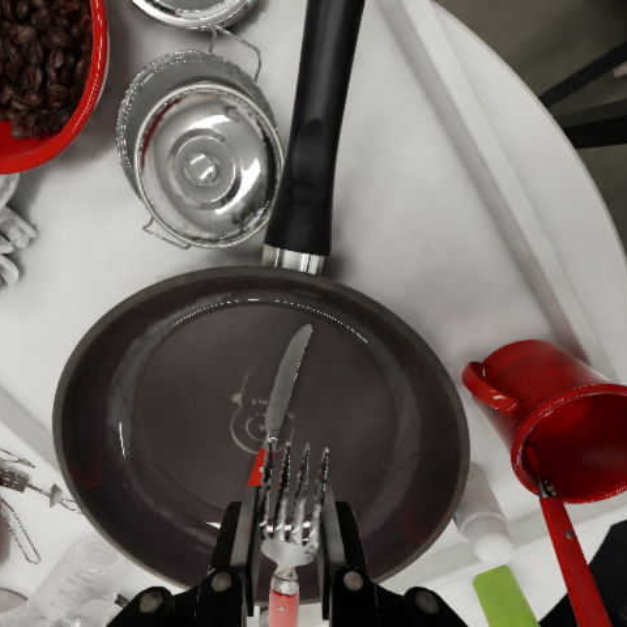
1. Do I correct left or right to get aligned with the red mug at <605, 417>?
right
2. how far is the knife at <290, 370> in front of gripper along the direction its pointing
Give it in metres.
approximately 0.155 metres
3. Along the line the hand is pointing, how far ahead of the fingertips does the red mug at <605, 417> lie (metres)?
approximately 0.113 metres
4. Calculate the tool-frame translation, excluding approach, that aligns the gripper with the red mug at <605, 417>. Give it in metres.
right 0.228 metres; down 0.023 metres
